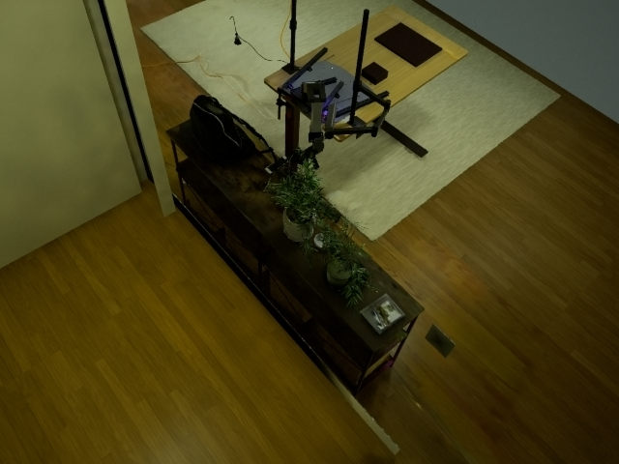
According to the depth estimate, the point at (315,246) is 9.2 feet from the camera.
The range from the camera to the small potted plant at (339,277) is 8.5 feet.
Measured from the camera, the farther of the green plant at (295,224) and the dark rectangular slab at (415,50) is the dark rectangular slab.
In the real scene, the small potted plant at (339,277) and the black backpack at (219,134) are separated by 3.3 feet, point to point.
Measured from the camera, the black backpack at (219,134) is 9.3 feet away.
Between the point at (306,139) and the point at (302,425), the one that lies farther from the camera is the point at (306,139).
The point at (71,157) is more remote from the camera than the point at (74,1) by 2.0 feet.
